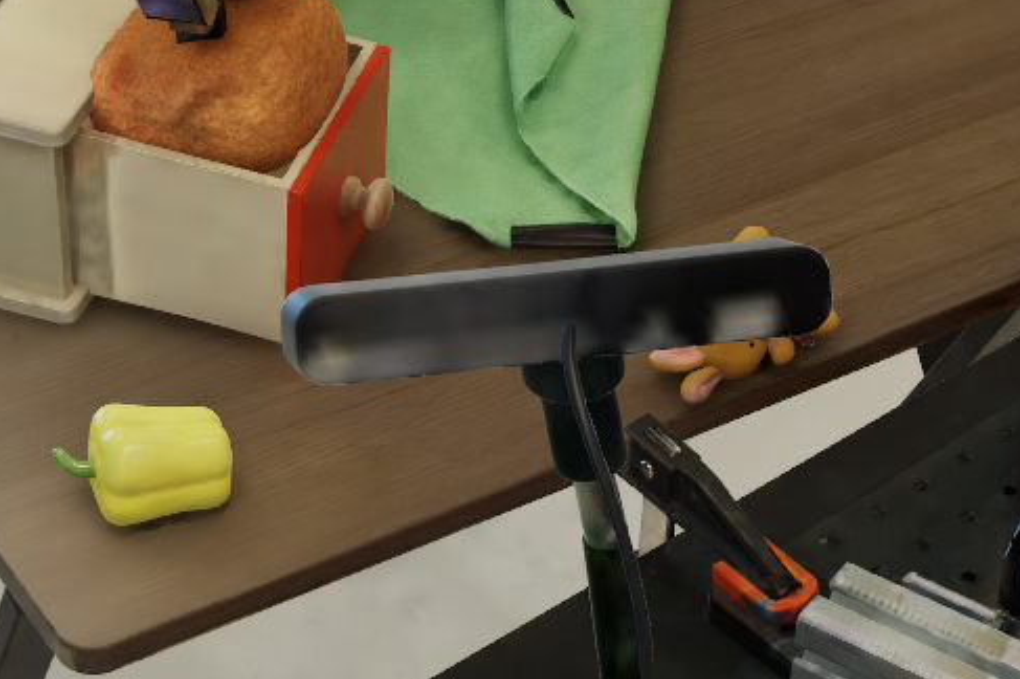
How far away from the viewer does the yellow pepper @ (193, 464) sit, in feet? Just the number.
4.9
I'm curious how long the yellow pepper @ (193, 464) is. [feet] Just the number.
0.2
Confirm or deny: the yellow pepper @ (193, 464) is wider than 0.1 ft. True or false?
true
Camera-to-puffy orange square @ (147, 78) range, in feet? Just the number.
5.1
